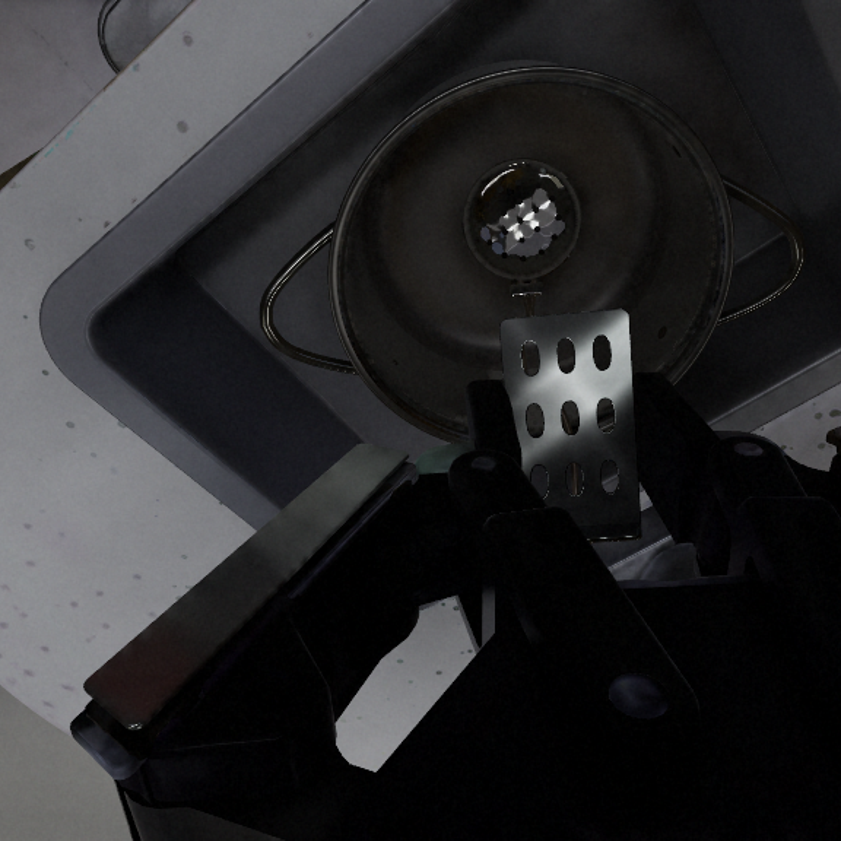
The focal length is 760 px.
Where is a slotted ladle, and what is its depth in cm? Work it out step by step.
Location: (538, 265)
Opposite edges: (481, 175), (563, 264)
Span in the image = sqrt((563 - 481)^2 + (264 - 175)^2) = 121 px
Actual span ≈ 4.4 cm
Depth = focal length * actual span / span in the image = 760 * 4.4 / 121 = 27.6 cm
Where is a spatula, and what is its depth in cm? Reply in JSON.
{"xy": [546, 332], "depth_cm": 16.2}
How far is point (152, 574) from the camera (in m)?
0.31
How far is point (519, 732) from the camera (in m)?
0.08
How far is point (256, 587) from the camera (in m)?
0.09
